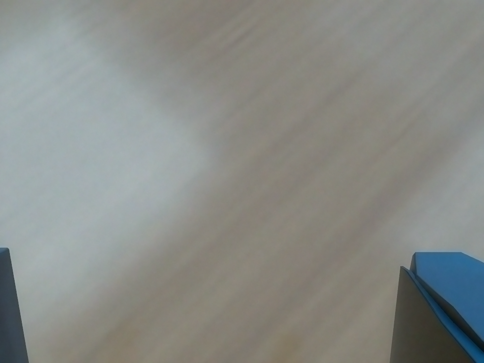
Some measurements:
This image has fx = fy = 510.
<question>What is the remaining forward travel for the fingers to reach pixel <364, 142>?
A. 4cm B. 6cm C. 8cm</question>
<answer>C</answer>
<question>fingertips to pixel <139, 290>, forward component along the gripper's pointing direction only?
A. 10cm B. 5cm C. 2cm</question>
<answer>B</answer>
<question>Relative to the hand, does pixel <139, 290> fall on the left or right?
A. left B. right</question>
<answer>A</answer>
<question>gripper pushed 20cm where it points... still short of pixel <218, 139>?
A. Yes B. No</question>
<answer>B</answer>
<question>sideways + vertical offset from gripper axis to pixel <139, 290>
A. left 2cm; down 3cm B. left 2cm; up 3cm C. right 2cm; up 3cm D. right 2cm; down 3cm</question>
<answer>A</answer>
